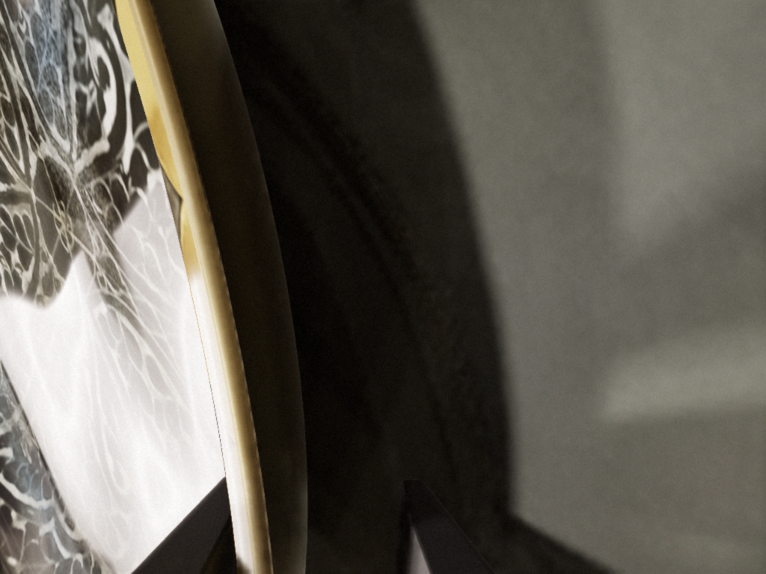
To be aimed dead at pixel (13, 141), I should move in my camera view up.
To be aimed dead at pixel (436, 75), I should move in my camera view up.
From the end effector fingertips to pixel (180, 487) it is 7.4 centimetres.
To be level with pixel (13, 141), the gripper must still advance 11.9 centimetres.
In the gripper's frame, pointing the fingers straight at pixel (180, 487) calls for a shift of 3.5 centimetres to the left and 4.0 centimetres down.
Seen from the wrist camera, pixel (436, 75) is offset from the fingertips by 1.6 centimetres to the right.
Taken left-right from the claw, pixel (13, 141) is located 8.5 centimetres to the left.
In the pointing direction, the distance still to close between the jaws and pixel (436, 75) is 1.1 centimetres.
